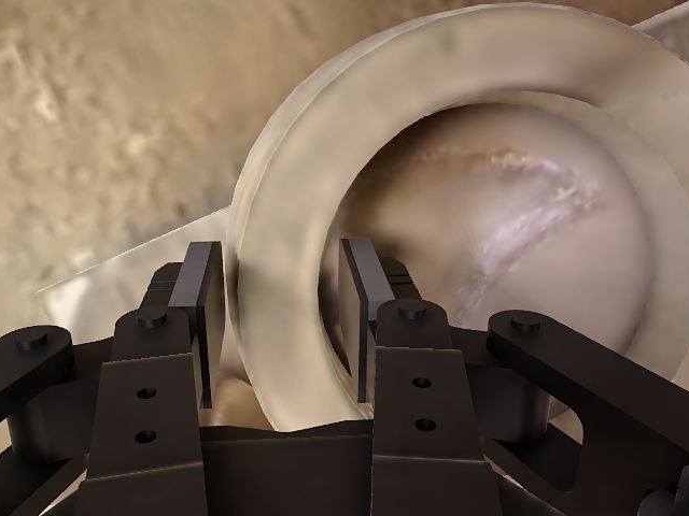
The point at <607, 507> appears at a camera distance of 9.6 centimeters.
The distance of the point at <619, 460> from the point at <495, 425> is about 2.5 centimeters.
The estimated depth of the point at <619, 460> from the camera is 9.2 centimeters.
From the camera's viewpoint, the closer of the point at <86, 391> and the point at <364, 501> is the point at <364, 501>.
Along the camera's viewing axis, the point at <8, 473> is 10.5 centimeters out.
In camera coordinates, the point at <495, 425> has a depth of 11.4 centimeters.
